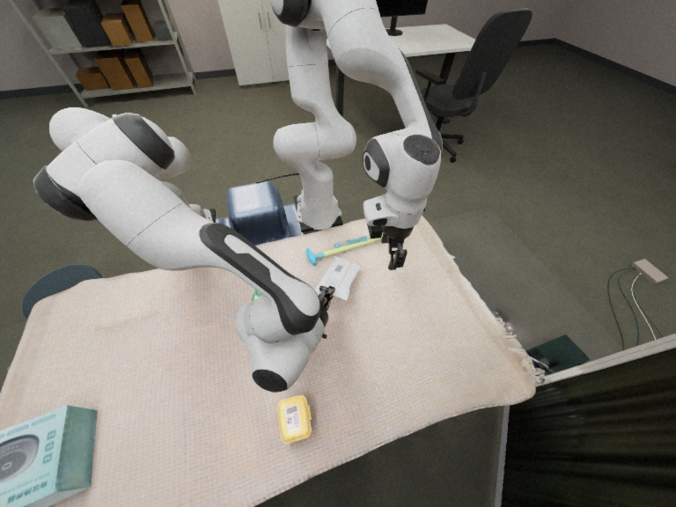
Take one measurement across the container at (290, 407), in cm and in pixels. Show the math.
Actual size ≈ 7.2 cm
Edges: (279, 420), (310, 417)
Size in pixels = √((310 - 279)² + (420 - 417)²) = 31 px
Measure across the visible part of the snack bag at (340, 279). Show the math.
Actual size ≈ 8.5 cm
Edges: (325, 273), (350, 284)
Size in pixels = √((350 - 325)² + (284 - 273)²) = 27 px
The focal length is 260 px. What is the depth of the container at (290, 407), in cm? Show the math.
Depth = focal length × actual size / size in pixels = 260 × 7.2 / 31 = 60.4 cm
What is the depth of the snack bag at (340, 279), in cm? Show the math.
Depth = focal length × actual size / size in pixels = 260 × 8.5 / 27 = 81.9 cm
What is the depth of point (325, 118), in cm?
74.7
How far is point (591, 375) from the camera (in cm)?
89.6
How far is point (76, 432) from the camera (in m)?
0.597
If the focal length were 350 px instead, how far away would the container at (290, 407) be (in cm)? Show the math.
Depth = focal length × actual size / size in pixels = 350 × 7.2 / 31 = 81.3 cm
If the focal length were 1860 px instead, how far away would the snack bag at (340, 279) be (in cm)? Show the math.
Depth = focal length × actual size / size in pixels = 1860 × 8.5 / 27 = 585.6 cm
